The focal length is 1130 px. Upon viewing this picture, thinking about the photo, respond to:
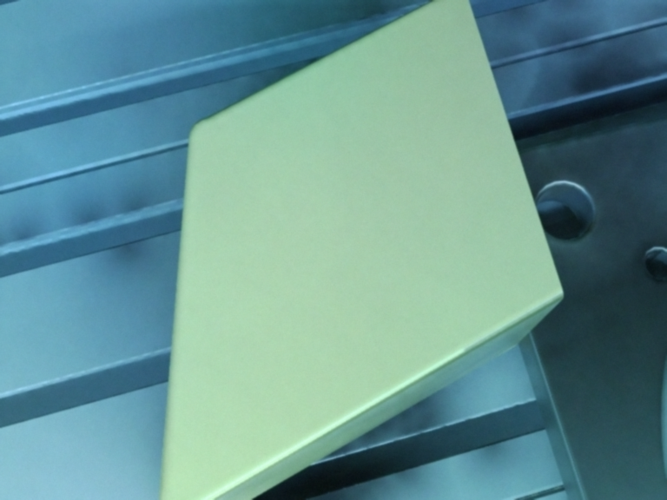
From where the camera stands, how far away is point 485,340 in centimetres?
24.8

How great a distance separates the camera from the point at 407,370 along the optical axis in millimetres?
245

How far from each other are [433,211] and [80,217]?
0.110 meters

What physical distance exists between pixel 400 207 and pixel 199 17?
0.361 feet

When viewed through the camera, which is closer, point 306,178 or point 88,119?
point 306,178

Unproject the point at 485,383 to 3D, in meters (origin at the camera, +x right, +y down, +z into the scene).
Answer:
(0.041, 0.036, 0.307)

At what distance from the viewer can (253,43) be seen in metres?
0.329

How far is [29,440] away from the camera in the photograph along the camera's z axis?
29.8 cm

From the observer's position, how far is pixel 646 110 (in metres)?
0.329

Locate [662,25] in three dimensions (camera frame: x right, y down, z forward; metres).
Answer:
(0.098, -0.067, 0.336)

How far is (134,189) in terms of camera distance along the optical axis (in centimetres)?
31.7

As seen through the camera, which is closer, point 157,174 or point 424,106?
point 424,106

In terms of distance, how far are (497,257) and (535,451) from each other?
0.075m

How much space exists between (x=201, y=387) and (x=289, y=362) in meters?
0.020

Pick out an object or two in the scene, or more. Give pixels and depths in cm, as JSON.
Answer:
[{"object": "yellow box", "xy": [375, 240], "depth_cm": 25.3}]

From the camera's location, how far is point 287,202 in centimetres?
25.4

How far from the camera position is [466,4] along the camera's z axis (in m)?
0.269

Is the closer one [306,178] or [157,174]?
[306,178]
